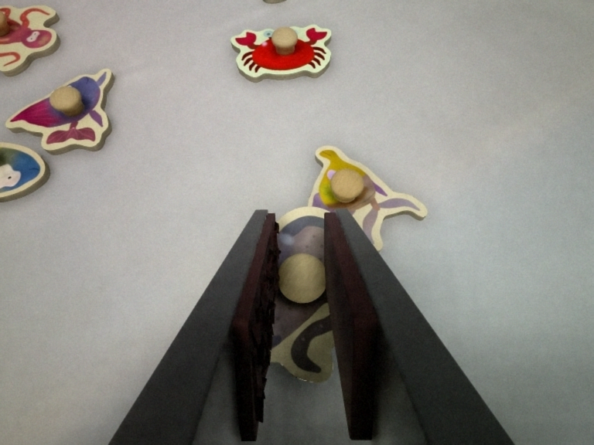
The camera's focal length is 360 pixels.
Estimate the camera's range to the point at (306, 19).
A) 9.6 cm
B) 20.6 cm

B) 20.6 cm

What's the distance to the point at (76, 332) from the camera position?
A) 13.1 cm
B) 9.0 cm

A) 13.1 cm

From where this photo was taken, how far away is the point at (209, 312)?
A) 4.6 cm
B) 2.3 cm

A) 4.6 cm

